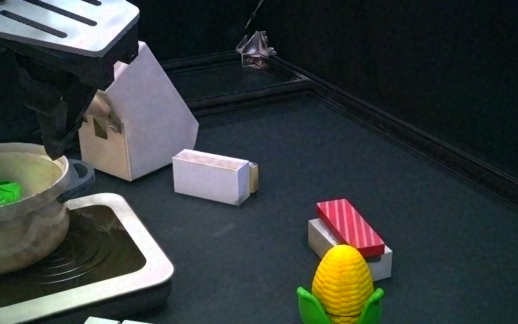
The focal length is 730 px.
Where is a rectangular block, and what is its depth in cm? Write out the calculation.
Position in the image: (254, 180)
Edge pixels: (253, 162), (254, 192)
Apparent span = √((254 − 253)² + (192 − 162)²) = 30 px
Actual span ≈ 2.8 cm
Depth = focal length × actual span / apparent span = 730 × 2.8 / 30 = 68.1 cm
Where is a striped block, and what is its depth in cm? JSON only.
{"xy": [349, 225], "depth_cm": 55.2}
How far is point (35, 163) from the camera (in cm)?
56.4
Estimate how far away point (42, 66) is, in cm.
37.6
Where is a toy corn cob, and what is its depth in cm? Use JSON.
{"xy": [344, 273], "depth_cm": 43.4}
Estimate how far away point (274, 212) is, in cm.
64.7
